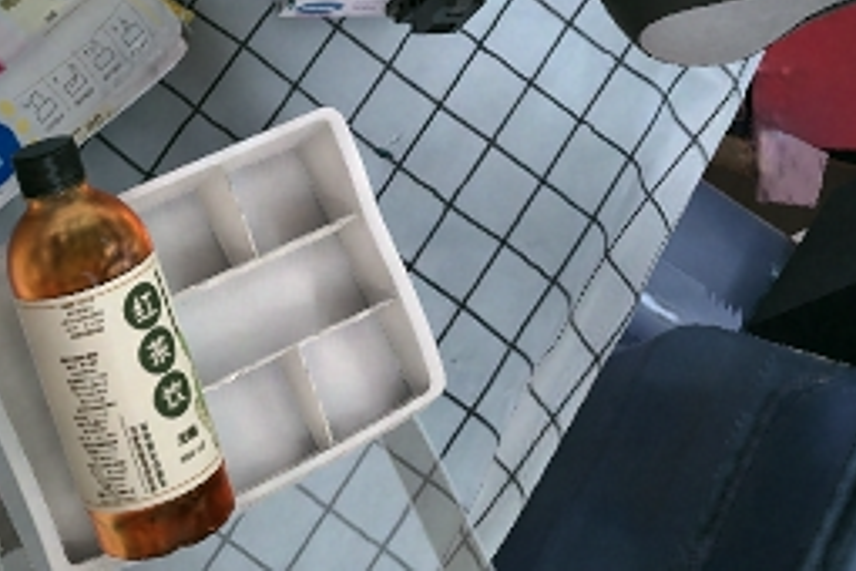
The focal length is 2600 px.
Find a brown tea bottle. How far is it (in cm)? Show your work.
Position in the image: (99, 340)
Edge pixels: (57, 193), (176, 550)
Apparent size = sqrt((176 - 57)**2 + (550 - 193)**2) = 376 px
Physical size ~ 17.1 cm
Depth = focal length * physical size / apparent size = 2600 * 17.1 / 376 = 118.2 cm
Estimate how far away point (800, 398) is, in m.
1.71
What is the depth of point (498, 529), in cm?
153.4
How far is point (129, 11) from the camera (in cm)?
144.0
